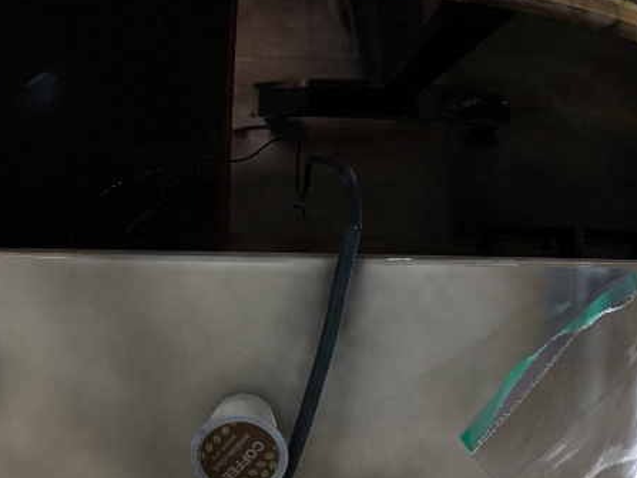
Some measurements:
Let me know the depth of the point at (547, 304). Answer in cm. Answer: Approx. 26.3 cm
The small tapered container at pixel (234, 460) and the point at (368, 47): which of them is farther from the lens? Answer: The point at (368, 47)
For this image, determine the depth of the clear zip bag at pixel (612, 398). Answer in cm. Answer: Approx. 20.9 cm
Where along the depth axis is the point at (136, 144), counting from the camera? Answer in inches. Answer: Approx. 41.9 in
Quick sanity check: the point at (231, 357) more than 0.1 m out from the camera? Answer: Yes
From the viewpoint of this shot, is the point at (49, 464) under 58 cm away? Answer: Yes
